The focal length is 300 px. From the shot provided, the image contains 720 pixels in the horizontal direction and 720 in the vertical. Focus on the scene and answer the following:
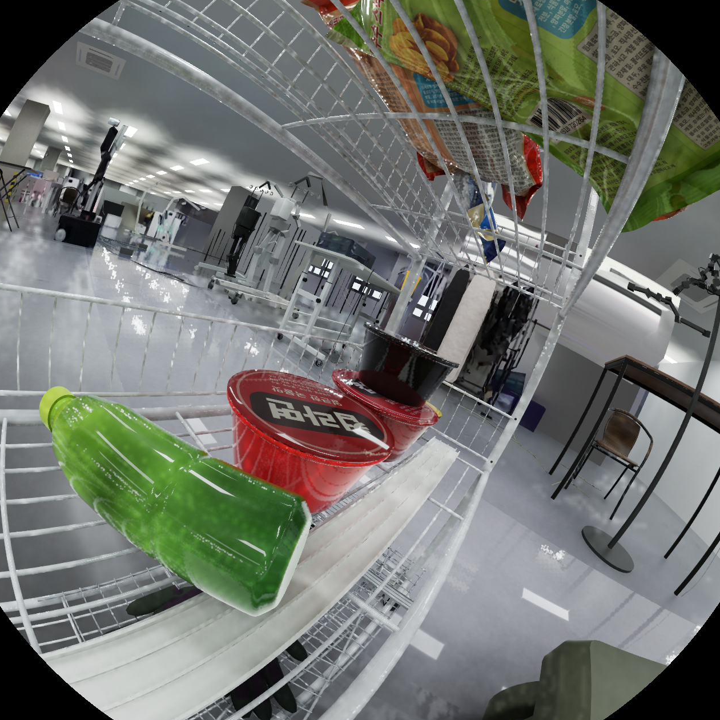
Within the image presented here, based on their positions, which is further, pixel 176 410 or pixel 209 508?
pixel 176 410

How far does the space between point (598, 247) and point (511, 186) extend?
0.076 m

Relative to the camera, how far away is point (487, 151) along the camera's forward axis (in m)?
0.158

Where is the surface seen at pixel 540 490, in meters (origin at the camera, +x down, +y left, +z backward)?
(0.778, -1.083, -1.449)

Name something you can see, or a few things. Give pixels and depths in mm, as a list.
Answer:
- red container (295, 444): 157 mm
- green container (92, 438): 92 mm
- noodle bowl (412, 361): 304 mm
- snack rack (575, 286): 244 mm

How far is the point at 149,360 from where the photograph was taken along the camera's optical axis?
97.6cm

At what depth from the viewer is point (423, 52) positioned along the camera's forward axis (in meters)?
0.076

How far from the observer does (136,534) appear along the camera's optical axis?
0.080 meters

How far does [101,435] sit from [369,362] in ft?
0.883

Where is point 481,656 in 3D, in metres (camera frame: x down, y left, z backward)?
(0.616, -0.254, -0.362)

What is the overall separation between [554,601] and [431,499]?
0.834 metres

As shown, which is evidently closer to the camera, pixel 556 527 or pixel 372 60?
pixel 372 60

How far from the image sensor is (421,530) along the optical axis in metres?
0.769

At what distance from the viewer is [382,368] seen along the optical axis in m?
0.318

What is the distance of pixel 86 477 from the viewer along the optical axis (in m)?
0.084

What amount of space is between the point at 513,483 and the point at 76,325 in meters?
2.285

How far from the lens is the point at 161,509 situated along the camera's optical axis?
0.084m

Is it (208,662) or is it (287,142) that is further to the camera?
(287,142)
